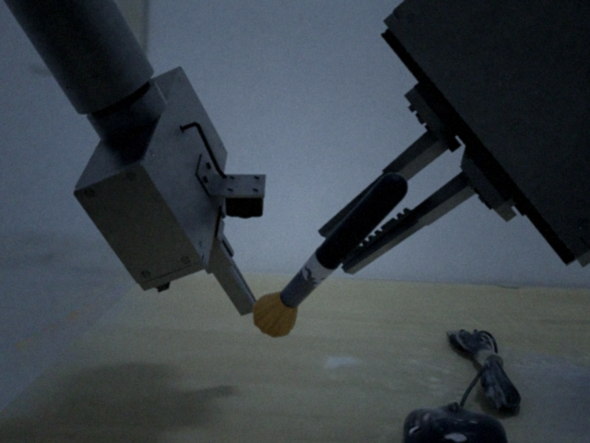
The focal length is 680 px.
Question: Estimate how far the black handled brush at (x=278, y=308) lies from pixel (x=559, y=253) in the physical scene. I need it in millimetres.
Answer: The black handled brush at (x=278, y=308) lies at a distance from pixel (x=559, y=253) of about 157 millimetres.

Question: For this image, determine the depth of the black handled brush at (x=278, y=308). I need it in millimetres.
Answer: The black handled brush at (x=278, y=308) has a depth from the camera of 379 millimetres.

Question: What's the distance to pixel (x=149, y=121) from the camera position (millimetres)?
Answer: The camera's distance to pixel (x=149, y=121) comes out to 395 millimetres.

